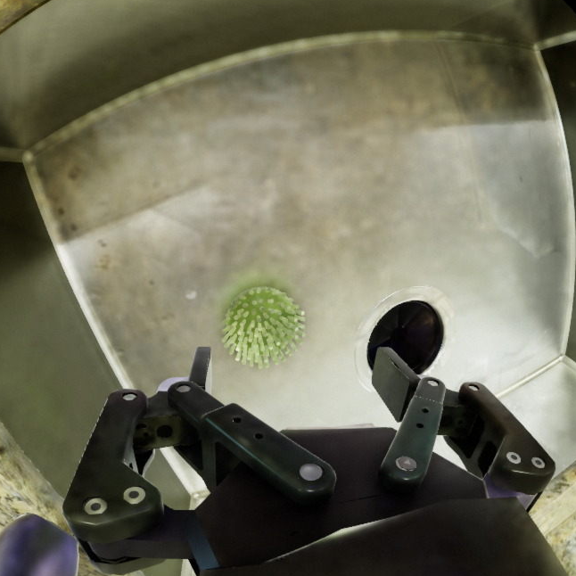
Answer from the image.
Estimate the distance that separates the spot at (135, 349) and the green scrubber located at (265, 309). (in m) Around 0.117m.
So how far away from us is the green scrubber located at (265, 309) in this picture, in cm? The depth is 22.9cm.
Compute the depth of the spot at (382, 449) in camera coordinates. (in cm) Depth: 8.3cm.
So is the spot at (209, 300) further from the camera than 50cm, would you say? no
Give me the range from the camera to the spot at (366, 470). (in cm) Looks like 7.4cm.
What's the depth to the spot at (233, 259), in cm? Looks like 24.1cm.
